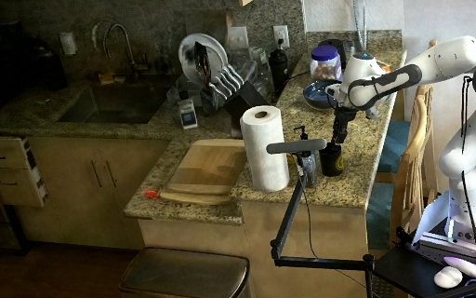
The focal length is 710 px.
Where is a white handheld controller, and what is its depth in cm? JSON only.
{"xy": [451, 274], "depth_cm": 231.7}
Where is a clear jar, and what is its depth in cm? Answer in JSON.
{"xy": [334, 68], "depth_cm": 304.0}
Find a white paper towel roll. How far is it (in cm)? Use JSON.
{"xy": [261, 164], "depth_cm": 248.1}
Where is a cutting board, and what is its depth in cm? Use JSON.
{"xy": [191, 199], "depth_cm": 275.0}
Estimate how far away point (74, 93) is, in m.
3.796
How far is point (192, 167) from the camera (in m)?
2.918
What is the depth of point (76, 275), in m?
3.858
